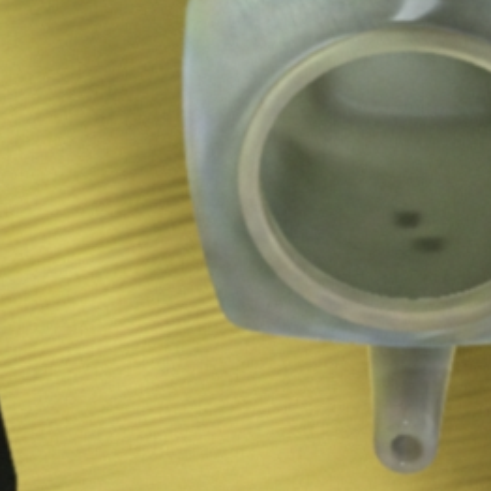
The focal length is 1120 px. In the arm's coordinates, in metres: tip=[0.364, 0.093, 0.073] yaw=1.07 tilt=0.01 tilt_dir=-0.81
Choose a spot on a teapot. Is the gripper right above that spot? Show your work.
Teapot: at (375, 47)
Spot straight below the gripper: (445, 26)
Offset right in the image ≈ -0.009 m
Offset up in the image ≈ 0.022 m
Image right, in the arm's axes = (cos(yaw), sin(yaw)) = (cos(1.07), sin(1.07)) = (0.480, 0.877)
Image up, in the arm's axes = (-sin(yaw), cos(yaw)) = (-0.877, 0.480)
Move = offset right × image right + offset up × image up = -0.009 × (0.480, 0.877) + 0.022 × (-0.877, 0.480) = (-0.024, 0.003) m
Target = tip + move = (0.364, 0.093) + (-0.024, 0.003) = (0.340, 0.096) m
Length of the move = √((-0.024)² + 0.003²) = 0.024 m
Lined up (within 0.02 m)? 0.024 ≥ 0.02, so no
